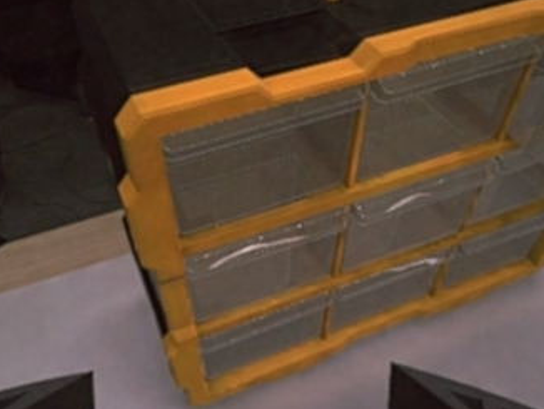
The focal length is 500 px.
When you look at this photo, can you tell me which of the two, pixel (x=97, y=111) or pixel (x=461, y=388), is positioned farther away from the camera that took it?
Probably pixel (x=97, y=111).
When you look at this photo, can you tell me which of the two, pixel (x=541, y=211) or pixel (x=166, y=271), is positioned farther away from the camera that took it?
Probably pixel (x=541, y=211).
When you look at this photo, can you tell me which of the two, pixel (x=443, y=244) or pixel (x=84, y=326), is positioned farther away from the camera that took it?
Probably pixel (x=84, y=326).
